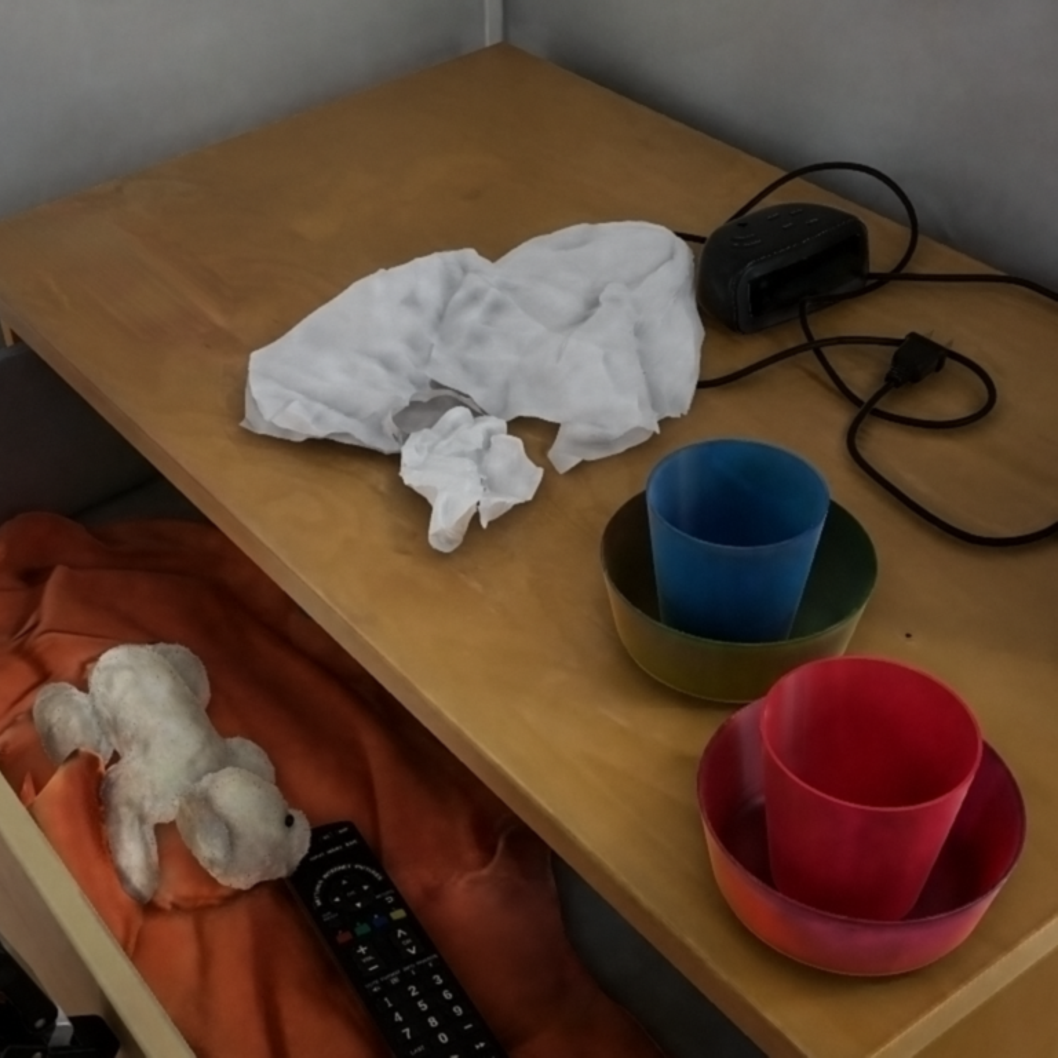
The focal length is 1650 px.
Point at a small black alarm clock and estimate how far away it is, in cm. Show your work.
Pixel: (769, 262)
Endpoints: (697, 293), (867, 232)
Size in pixels = √((867 − 697)² + (293 − 232)²) = 181 px
Real size ≈ 10.5 cm
Depth = focal length × real size / size in pixels = 1650 × 10.5 / 181 = 95.7 cm
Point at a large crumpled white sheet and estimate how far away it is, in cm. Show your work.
Pixel: (488, 361)
Endpoints: (245, 412), (700, 323)
Size in pixels = √((700 − 245)² + (412 − 323)²) = 464 px
Real size ≈ 26.1 cm
Depth = focal length × real size / size in pixels = 1650 × 26.1 / 464 = 92.8 cm
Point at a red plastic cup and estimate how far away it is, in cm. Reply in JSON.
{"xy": [900, 792], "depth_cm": 64.6}
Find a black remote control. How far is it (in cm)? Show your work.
Pixel: (407, 989)
Endpoints: (347, 984), (426, 932)
Size in pixels = √((426 − 347)² + (984 − 932)²) = 95 px
Real size ≈ 5.1 cm
Depth = focal length × real size / size in pixels = 1650 × 5.1 / 95 = 88.6 cm
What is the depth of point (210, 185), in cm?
115.4
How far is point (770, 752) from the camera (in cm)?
59.2
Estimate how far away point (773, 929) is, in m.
0.608
